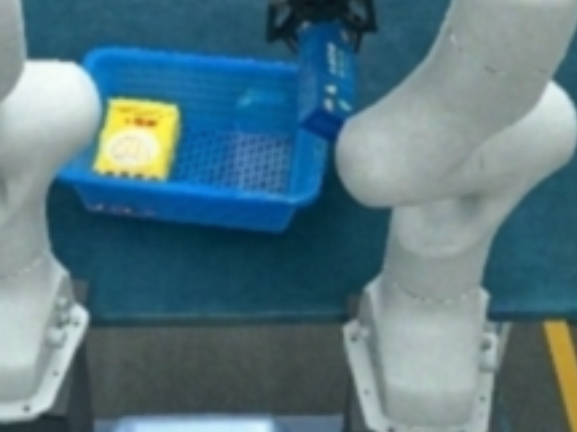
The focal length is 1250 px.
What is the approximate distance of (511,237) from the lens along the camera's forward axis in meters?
1.69

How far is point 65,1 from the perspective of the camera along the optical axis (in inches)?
78.43

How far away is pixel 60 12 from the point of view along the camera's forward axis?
197.2cm

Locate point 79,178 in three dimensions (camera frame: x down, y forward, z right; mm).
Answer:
(-47, 1575, -266)

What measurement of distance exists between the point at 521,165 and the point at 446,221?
0.12m

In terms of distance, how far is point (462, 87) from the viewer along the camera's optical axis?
1.16m

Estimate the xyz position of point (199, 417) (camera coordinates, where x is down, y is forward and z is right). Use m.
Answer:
(0.229, 1.435, -0.101)

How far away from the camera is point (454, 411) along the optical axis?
1.44m

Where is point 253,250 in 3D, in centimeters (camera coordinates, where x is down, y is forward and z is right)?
(4.6, 164.5, -4.6)

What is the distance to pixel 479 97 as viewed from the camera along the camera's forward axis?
115.5cm

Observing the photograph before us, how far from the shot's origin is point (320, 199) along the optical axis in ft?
5.62

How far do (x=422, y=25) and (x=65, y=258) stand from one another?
0.72 m

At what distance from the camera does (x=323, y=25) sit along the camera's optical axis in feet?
5.38

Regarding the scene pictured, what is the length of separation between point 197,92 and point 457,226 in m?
0.55

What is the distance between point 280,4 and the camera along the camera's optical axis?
1.62 metres
